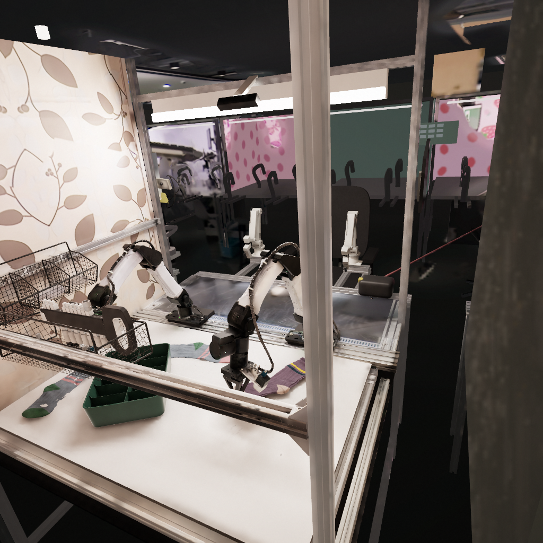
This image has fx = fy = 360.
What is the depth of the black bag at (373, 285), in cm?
169.7
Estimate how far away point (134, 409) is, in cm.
110.7
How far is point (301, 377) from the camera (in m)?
1.237
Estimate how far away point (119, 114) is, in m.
1.634
